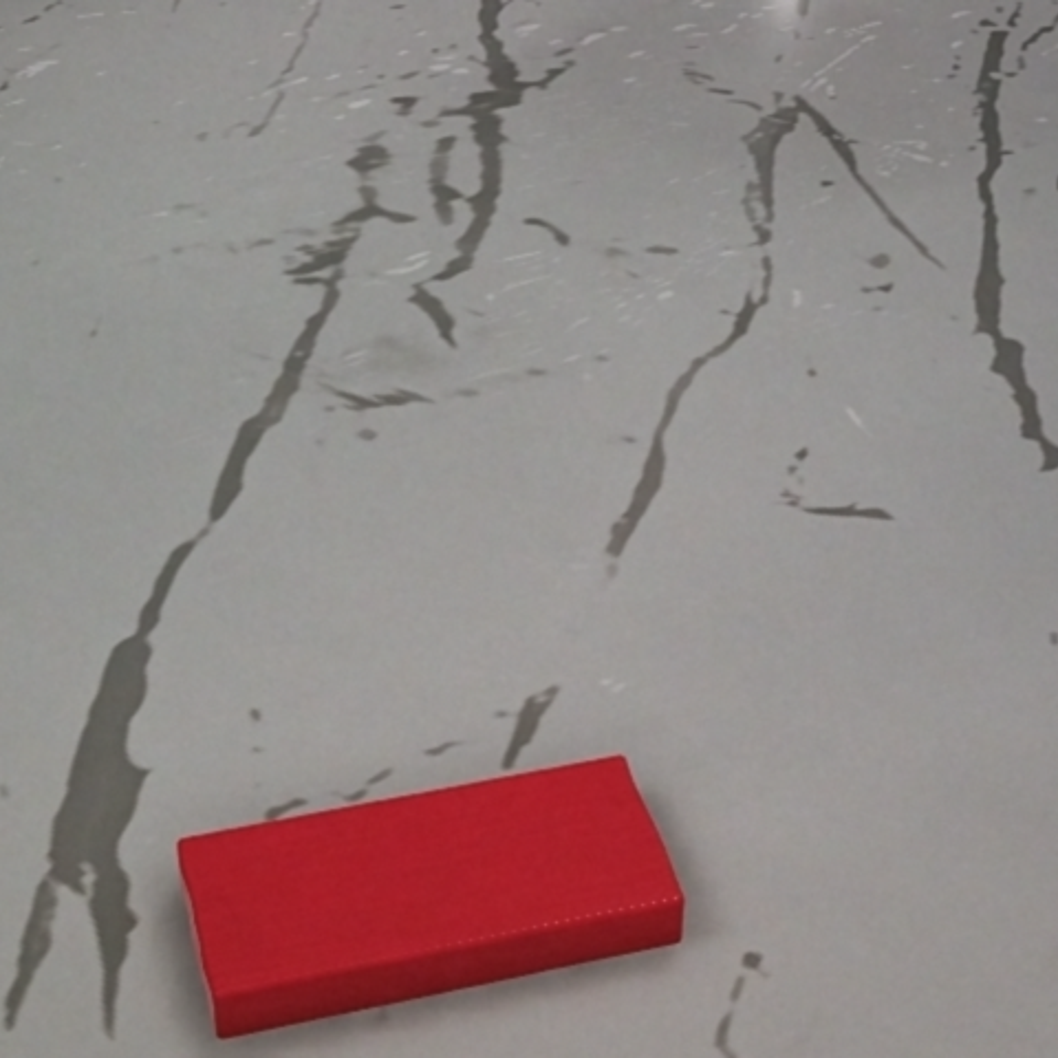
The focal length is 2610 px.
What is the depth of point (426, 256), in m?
0.33
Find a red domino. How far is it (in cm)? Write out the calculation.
Location: (380, 942)
Edge pixels: (191, 940), (663, 841)
Size in pixels = sqrt((663 - 191)^2 + (940 - 841)^2) = 482 px
Physical size: about 4.4 cm
Depth = focal length * physical size / size in pixels = 2610 * 4.4 / 482 = 23.8 cm
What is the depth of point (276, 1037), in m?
0.23
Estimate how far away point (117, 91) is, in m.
0.35
